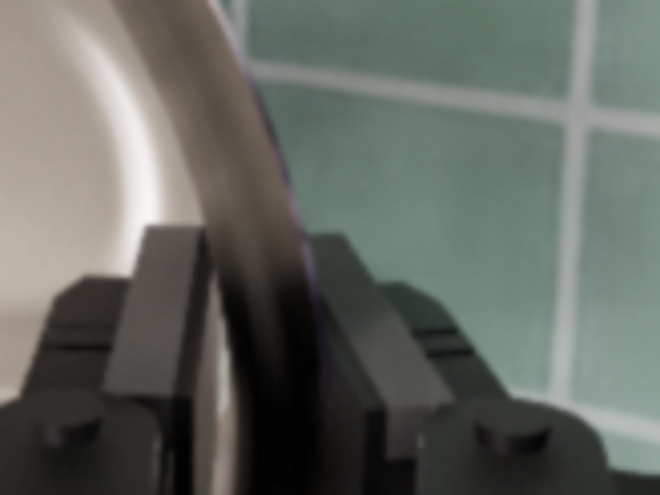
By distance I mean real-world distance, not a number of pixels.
The point at (605, 275) is how far from the point at (315, 420)? Roughly is fine. Say it as you would aloud.
nine centimetres
What is the depth value of the point at (541, 74)? Roughly is fine. Say it as you would aloud.
twenty-one centimetres
I'm checking: the point at (74, 275) further than 8.1 centimetres from the camera?
yep
Which is nearer to the camera, would you say: the point at (541, 38) or the point at (456, 384)?
the point at (456, 384)
How far does the camera sit from the point at (315, 420)? Roughly is fine. Say it as you would aloud.
thirteen centimetres
Next, the distance between the point at (456, 384) and the point at (74, 275). Roughly is fine. Say it as you would aloud.
seven centimetres
How far from the camera would you say the point at (605, 275) is? Roughly is fine. Say it as you would aloud.
twenty-one centimetres
